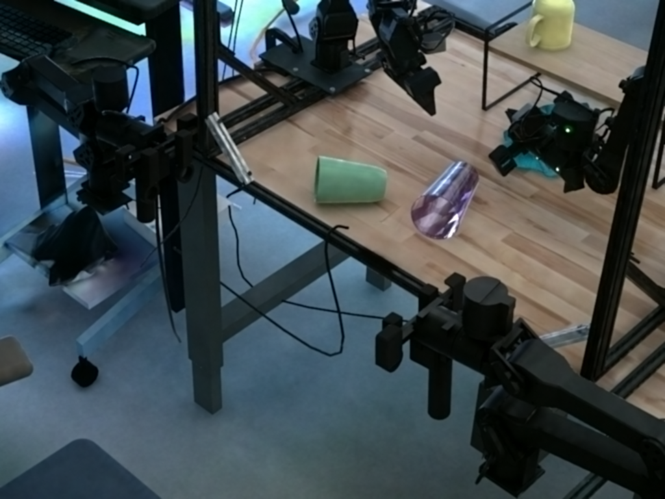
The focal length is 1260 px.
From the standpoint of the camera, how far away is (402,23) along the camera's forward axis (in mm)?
2076

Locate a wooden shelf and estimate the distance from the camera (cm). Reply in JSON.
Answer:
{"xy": [588, 49], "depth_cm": 245.6}

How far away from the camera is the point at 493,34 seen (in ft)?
9.04

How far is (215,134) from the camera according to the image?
7.624 ft

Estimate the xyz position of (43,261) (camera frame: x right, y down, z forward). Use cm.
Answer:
(-72.5, 3.0, 316.3)

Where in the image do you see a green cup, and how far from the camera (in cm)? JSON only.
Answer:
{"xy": [354, 187], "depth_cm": 224.6}

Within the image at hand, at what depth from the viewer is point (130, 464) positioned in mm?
2850

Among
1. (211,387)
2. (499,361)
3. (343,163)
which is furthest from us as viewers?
(211,387)

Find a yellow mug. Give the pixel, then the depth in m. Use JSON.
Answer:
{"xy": [555, 23], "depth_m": 2.411}

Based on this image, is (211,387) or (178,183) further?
(211,387)

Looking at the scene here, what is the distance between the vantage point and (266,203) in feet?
7.57

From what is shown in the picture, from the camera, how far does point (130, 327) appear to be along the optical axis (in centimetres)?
320.5

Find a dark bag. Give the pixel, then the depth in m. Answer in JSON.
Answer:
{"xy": [76, 247], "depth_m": 3.136}

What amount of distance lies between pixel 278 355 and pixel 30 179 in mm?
1042

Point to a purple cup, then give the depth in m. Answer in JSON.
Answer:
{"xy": [445, 201], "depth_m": 2.291}

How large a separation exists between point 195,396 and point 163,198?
47.9 cm

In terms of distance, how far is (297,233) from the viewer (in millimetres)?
3526

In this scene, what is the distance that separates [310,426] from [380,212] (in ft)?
2.78

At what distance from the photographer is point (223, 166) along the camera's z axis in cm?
237.5

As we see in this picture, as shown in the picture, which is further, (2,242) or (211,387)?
(2,242)

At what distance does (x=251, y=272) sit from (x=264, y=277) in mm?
41

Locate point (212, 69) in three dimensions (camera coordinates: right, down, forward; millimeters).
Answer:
(-216, -325, 2276)
